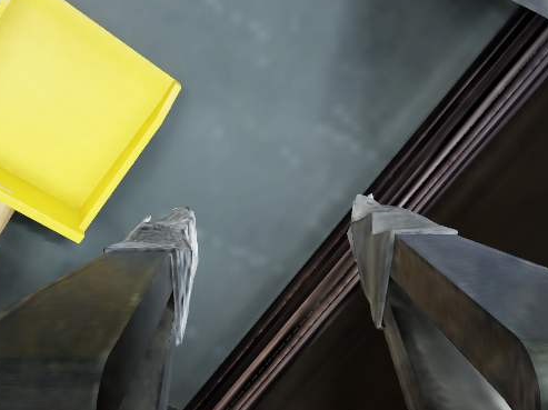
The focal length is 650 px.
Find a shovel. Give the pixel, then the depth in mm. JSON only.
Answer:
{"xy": [30, 75], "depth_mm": 235}

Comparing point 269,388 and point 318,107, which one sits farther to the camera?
point 269,388

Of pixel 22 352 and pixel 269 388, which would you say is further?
pixel 269 388

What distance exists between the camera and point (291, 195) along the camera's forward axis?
288mm

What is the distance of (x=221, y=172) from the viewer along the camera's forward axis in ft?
0.90

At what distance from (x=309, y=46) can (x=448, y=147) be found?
7.2 cm

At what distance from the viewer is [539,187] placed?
0.25 metres

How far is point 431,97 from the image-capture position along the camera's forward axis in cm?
28.4

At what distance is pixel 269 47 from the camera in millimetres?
256

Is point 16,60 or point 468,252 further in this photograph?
point 16,60

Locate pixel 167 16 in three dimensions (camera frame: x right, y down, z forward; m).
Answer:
(-0.039, -0.070, 0.241)

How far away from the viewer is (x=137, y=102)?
24.9 cm

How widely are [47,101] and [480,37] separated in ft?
0.58

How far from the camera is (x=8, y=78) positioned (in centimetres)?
23.3

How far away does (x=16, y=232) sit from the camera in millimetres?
264

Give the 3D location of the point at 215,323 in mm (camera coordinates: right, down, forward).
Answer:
(-28, 57, 310)

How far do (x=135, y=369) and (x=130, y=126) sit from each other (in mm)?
171
